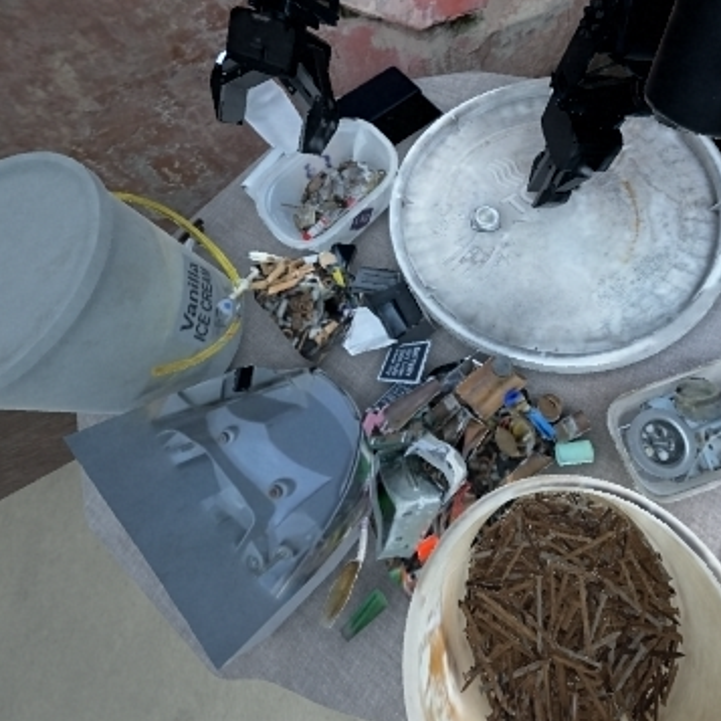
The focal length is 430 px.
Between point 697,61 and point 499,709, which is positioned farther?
point 499,709

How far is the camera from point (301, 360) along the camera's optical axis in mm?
614

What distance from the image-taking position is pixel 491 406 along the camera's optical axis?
45.1 centimetres

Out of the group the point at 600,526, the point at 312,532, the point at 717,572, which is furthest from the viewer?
the point at 312,532

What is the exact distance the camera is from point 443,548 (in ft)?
1.03

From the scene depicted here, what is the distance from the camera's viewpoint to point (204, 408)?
0.56 metres

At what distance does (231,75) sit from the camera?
0.44m

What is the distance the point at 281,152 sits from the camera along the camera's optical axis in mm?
665

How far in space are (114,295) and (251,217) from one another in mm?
297

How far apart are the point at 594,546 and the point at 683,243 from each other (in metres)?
0.36

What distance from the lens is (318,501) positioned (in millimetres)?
460

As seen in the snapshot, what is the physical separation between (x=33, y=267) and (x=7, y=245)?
0.05 meters

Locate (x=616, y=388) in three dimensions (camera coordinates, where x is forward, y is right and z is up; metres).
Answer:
(0.437, 0.293, -0.030)

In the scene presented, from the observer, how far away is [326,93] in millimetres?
391

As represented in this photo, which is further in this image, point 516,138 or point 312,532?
point 516,138

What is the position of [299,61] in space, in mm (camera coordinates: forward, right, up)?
(397, -53, 290)

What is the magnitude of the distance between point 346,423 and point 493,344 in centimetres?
18.5
